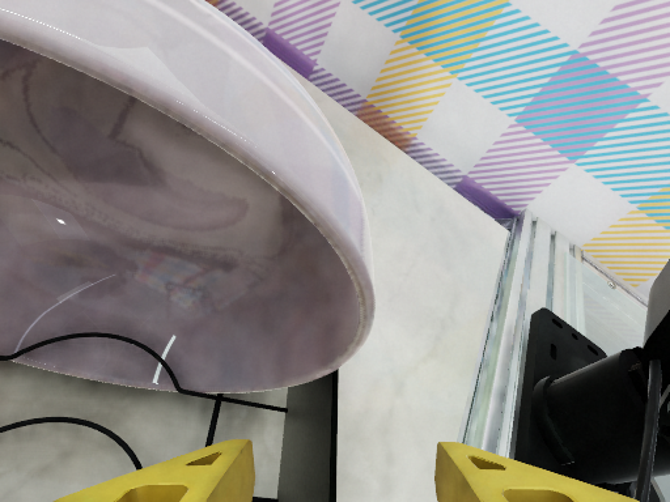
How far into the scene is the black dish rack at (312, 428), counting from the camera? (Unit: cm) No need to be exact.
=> 14 centimeters.
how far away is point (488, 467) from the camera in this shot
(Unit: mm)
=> 72 millimeters.
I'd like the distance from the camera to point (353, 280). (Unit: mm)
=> 80 millimeters.
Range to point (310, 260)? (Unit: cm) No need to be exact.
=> 15 centimeters.
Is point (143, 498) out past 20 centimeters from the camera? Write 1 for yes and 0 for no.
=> 0
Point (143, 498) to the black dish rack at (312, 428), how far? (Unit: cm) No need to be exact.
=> 8 centimeters.
